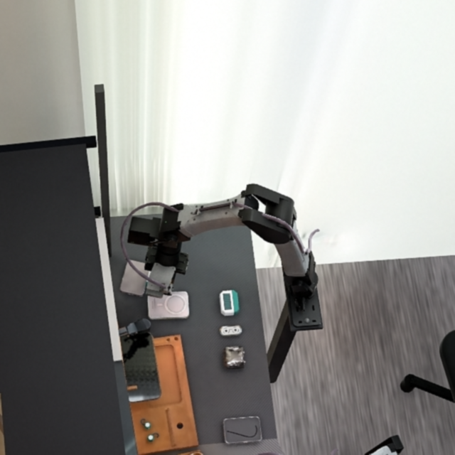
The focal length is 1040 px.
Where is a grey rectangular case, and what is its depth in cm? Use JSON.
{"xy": [246, 432], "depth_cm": 245.1}
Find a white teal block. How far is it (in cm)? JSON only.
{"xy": [231, 298], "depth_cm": 257.9}
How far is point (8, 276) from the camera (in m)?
1.98
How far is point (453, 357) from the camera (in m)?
2.88
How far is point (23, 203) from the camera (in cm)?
204.5
